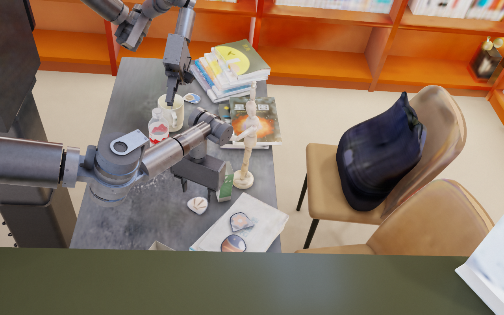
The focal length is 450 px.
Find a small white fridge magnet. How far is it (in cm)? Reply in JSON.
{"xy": [199, 202], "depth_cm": 138.1}
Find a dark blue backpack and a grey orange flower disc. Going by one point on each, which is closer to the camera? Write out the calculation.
Dark blue backpack: at (378, 145), depth: about 171.9 cm
Grey orange flower disc: at (238, 219), depth: about 125.7 cm
Comparison: 125.7 < 171.9
Answer: grey orange flower disc
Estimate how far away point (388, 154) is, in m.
1.674
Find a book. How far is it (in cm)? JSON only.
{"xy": [207, 71], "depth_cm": 175.4}
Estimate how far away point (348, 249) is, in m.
1.650
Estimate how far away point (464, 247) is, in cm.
133.2
